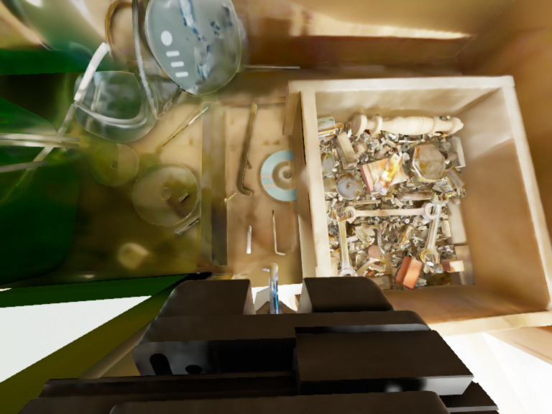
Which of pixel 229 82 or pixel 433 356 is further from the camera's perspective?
pixel 229 82

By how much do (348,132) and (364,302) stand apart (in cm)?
32.0

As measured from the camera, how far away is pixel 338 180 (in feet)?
0.97

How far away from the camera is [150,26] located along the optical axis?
0.848ft

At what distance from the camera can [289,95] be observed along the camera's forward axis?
9.61 inches

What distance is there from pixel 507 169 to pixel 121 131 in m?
0.61

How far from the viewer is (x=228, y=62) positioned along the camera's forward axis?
30.1 centimetres

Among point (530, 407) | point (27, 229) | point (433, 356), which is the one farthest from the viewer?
point (530, 407)

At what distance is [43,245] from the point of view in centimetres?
28.1

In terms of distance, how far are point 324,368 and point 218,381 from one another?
2.0 centimetres

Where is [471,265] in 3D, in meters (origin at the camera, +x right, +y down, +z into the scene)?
(0.323, 0.096, 0.298)

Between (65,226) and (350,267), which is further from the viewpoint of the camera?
(65,226)

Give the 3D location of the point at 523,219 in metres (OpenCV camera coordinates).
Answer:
(0.323, 0.016, 0.236)

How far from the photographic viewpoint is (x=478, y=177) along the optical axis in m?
0.28

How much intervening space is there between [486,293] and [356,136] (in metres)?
0.31

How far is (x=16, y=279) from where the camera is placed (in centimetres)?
26.8

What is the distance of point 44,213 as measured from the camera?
0.28 m
